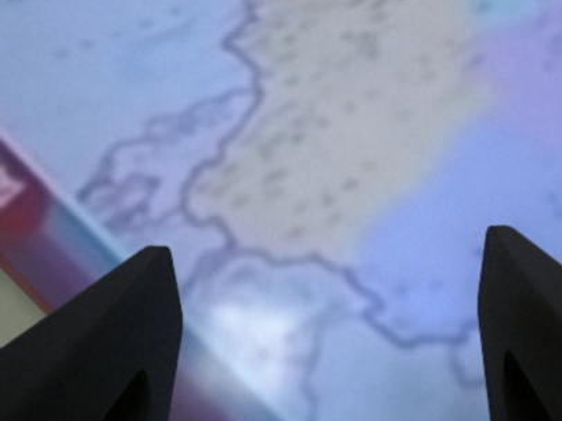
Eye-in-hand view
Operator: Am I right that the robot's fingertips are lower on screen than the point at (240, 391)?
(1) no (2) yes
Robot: 1
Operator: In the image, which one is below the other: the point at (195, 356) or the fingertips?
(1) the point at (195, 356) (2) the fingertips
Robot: 1
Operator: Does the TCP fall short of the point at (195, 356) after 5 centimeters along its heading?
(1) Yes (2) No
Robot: 2
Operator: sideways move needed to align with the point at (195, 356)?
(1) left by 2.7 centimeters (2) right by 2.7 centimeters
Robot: 1
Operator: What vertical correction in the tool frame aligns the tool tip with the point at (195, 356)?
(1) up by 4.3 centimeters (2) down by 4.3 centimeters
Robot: 2
